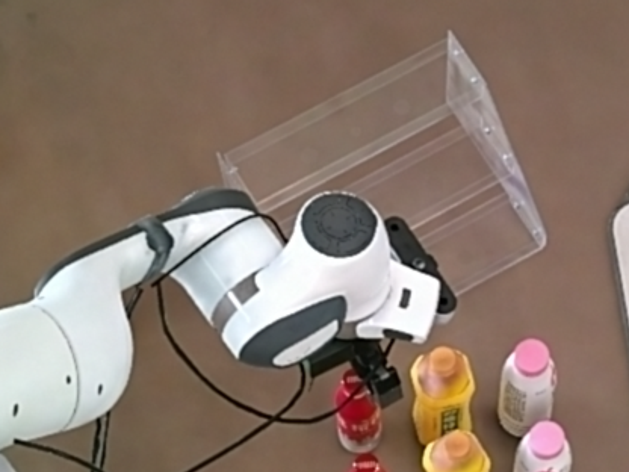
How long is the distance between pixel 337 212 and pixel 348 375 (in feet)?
1.313

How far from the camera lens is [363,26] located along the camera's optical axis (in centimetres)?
257.1

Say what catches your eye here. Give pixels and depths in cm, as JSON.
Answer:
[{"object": "clear acrylic rack", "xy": [347, 141], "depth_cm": 233.2}]

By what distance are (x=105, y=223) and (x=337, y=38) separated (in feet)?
1.243

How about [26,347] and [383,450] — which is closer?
[26,347]

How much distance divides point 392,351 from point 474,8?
480mm

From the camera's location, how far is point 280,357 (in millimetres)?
1844

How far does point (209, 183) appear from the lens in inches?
98.11

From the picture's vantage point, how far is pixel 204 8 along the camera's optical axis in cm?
259.3

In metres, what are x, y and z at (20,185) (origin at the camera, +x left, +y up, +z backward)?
(0.359, 0.061, -2.504)

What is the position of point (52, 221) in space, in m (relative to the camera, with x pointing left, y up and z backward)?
(0.318, 0.017, -2.482)

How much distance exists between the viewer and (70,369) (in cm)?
164.7

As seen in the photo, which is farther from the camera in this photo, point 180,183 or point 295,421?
point 180,183

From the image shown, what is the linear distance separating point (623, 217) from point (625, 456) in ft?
0.991

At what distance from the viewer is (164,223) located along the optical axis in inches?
72.48

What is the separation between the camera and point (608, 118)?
2.500m

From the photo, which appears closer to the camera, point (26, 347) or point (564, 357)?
point (26, 347)

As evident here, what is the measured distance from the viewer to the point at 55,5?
2.606 m
